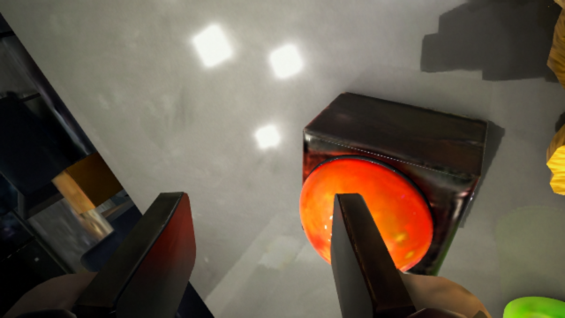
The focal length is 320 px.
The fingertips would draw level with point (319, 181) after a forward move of 11 centimeters.
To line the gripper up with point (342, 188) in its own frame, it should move 4 centimeters right and 4 centimeters down.
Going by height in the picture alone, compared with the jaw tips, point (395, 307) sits lower.
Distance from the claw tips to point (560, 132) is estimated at 18 centimeters.
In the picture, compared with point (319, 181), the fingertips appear lower.
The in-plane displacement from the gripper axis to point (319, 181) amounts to 3 centimeters right and 4 centimeters down.
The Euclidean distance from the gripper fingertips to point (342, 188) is 11 centimeters.
